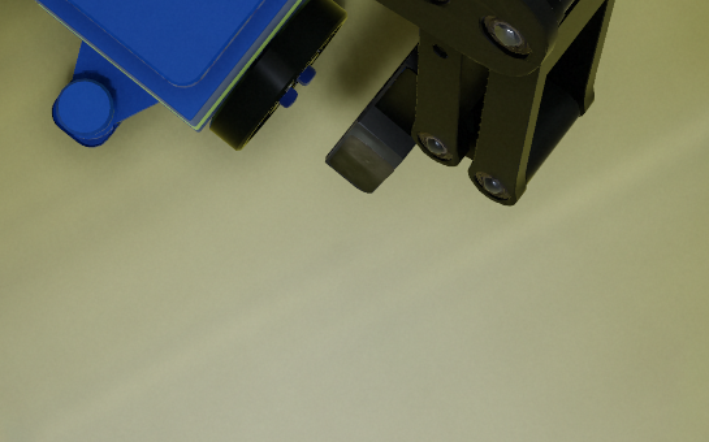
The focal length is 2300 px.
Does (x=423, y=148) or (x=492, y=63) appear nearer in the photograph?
(x=492, y=63)

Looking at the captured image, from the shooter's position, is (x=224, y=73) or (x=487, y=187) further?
(x=224, y=73)

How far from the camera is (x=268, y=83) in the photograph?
1.097ft

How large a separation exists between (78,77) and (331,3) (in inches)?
1.59

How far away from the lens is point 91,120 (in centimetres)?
34.1

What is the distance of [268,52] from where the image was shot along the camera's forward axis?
1.096ft

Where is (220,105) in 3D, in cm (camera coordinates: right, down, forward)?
(-2.0, -1.8, 35.1)

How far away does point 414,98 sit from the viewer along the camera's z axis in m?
0.282

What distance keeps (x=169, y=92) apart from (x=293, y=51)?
0.083 ft

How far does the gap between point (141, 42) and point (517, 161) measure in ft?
0.215

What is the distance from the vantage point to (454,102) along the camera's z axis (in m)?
0.269

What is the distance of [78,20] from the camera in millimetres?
316

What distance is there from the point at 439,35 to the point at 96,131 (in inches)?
4.07

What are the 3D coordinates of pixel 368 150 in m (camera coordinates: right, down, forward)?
(0.002, -0.009, 0.294)

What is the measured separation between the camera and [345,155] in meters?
0.300

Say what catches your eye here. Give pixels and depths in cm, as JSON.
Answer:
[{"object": "black wheel", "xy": [303, 30], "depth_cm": 33.6}]

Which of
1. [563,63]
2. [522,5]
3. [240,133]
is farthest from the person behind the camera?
[240,133]

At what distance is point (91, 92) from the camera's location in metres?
0.341
